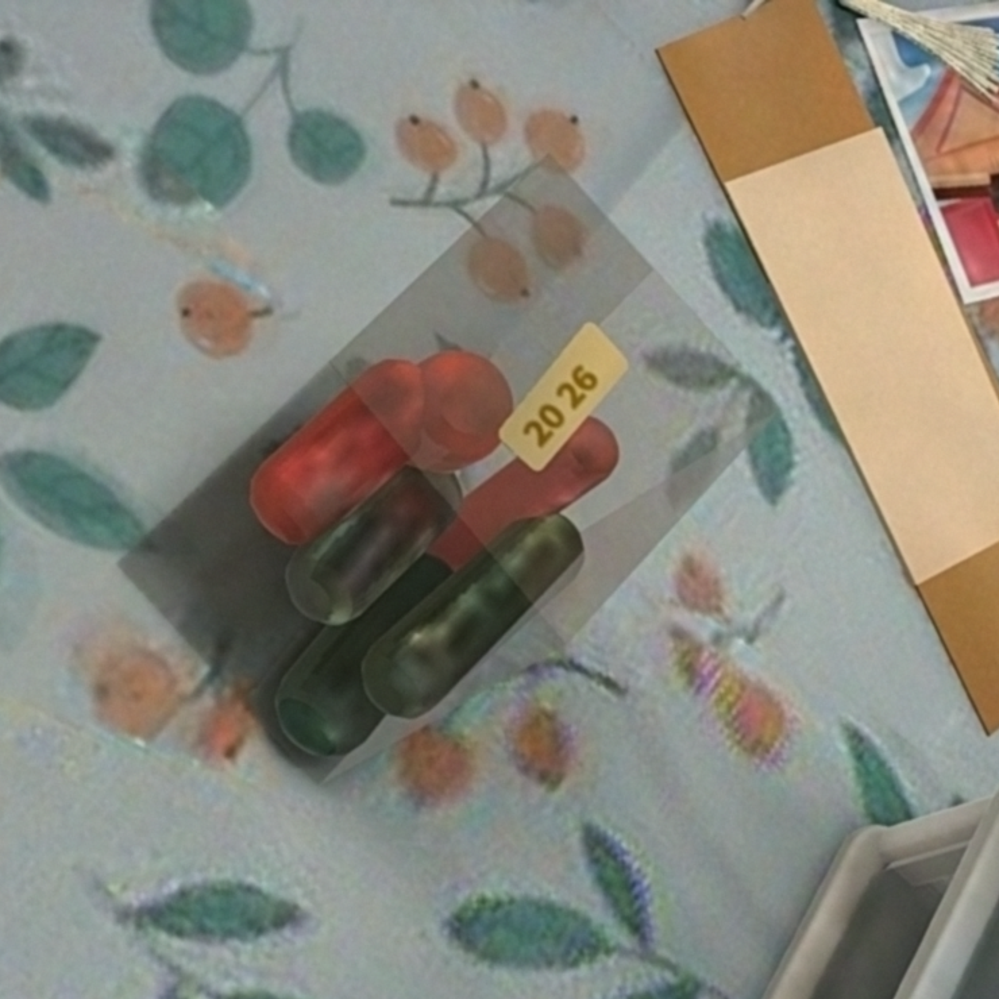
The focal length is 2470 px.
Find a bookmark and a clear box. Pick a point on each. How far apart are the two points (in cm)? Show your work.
Bookmark: at (994, 502), depth ≈ 72.3 cm
Clear box: at (473, 488), depth ≈ 49.9 cm
Gap across the image ≈ 16.2 cm
Depth gap = 72.3 - 49.9 = 22.4 cm
Total distance = √(gap across the image² + depth gap²) = √(16.2² + 22.4²) = 27.6 cm
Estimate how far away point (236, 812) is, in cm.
58.6
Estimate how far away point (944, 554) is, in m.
0.71
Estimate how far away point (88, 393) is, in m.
0.59
